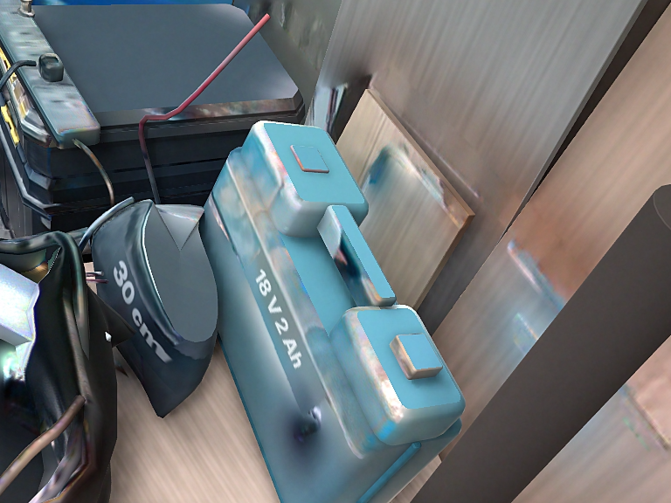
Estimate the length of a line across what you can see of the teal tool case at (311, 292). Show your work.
Actual span: about 46.9 cm
Endpoints: (250, 130), (391, 500)
Apparent span = sqrt((391 - 250)^2 + (500 - 130)^2) = 396 px
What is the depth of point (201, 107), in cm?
124.7
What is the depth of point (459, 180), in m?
1.041
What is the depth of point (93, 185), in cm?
125.6
